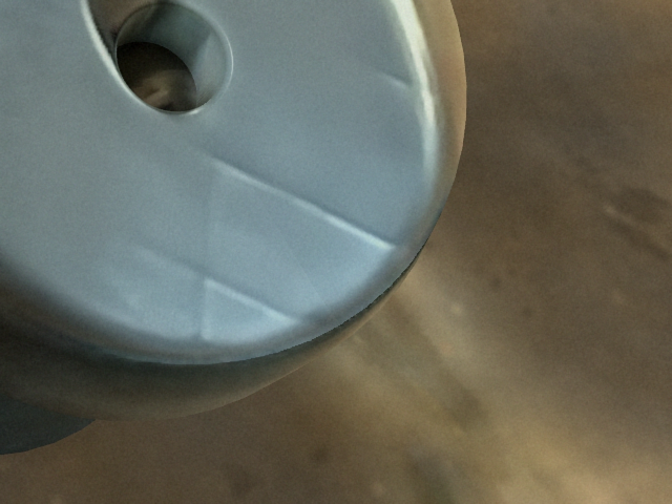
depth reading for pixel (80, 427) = 1169mm
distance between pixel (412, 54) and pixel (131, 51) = 128mm
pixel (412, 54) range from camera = 870mm
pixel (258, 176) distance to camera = 827mm
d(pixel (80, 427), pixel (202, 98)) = 362mm
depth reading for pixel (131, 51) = 872mm
